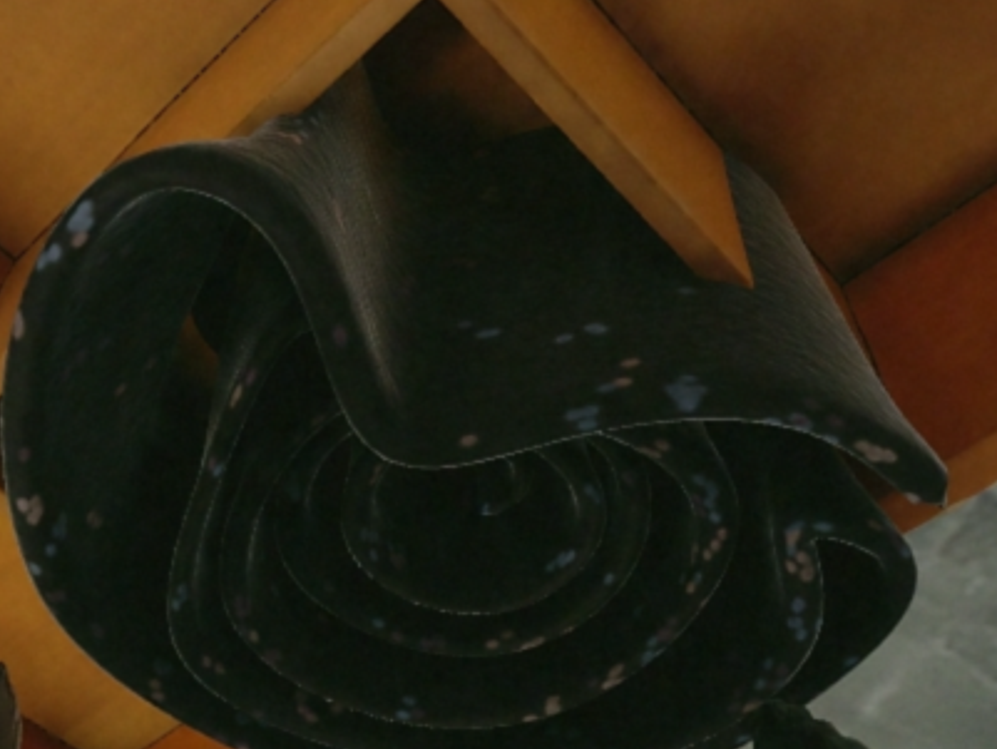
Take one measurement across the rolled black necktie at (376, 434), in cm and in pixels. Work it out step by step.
Real span ≈ 9.4 cm
Endpoints: (7, 341), (917, 572)
Apparent span = √((917 - 7)² + (572 - 341)²) = 939 px
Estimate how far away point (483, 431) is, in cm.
12.5
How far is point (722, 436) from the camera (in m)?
0.168
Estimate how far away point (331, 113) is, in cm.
13.9
